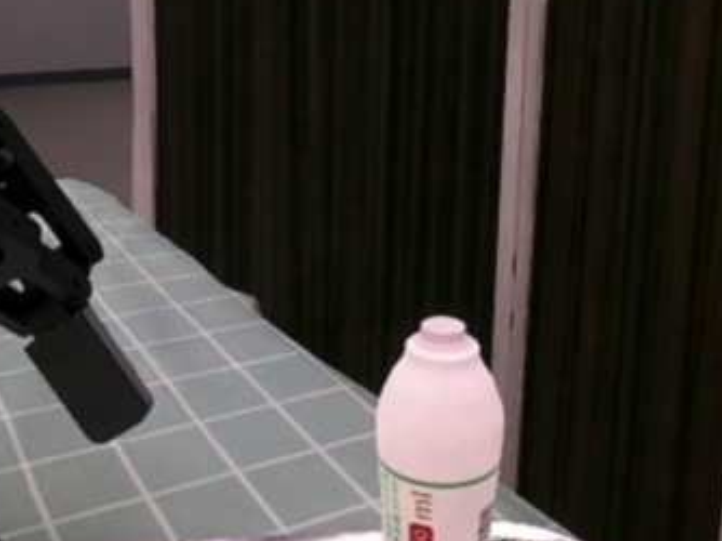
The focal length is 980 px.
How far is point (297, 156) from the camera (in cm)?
110.3
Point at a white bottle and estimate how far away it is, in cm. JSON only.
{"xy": [457, 442], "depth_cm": 25.6}
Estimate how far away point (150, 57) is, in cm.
118.6
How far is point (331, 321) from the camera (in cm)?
111.3
